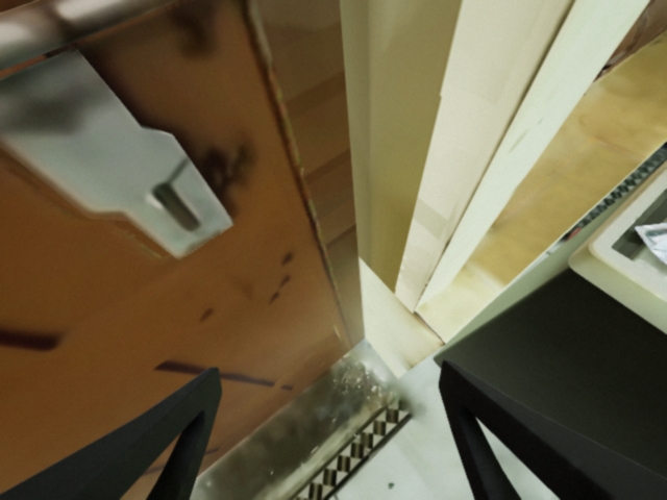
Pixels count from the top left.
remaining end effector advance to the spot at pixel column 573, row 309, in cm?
19.4 cm

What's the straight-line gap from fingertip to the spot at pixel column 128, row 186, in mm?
138 mm

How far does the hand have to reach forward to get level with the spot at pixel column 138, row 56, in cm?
6.2 cm

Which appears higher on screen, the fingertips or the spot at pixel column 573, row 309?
The spot at pixel column 573, row 309

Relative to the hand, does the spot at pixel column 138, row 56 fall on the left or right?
Left

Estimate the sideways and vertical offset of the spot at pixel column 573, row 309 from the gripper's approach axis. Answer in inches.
Right by 11.9 in / down by 3.8 in

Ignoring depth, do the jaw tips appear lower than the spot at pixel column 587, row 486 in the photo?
No

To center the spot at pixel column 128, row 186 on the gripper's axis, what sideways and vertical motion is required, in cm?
Left by 10.4 cm / up by 6.9 cm

